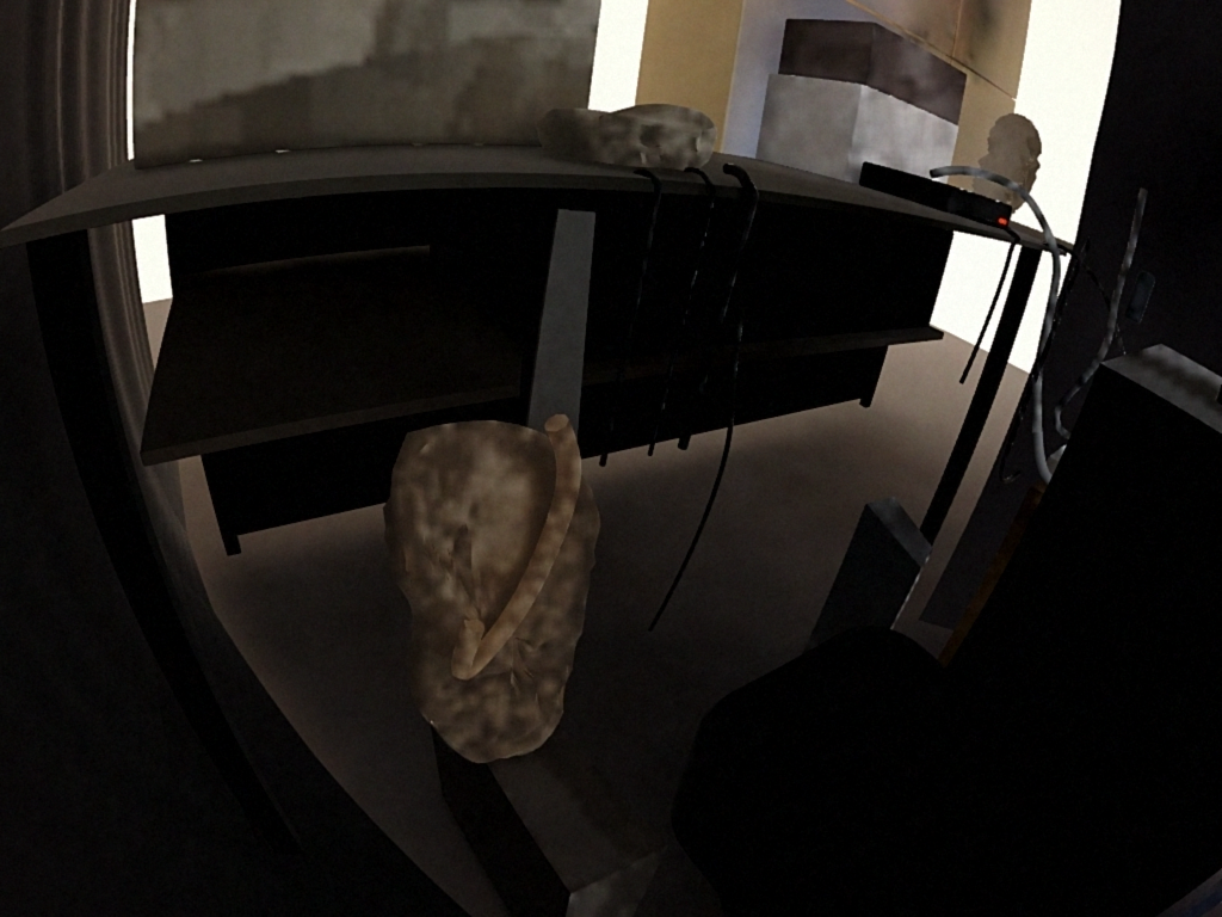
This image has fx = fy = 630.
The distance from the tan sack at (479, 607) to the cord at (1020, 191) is 848mm.
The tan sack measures 108mm across.
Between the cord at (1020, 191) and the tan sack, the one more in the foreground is the tan sack.
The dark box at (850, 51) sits 738mm from the camera.
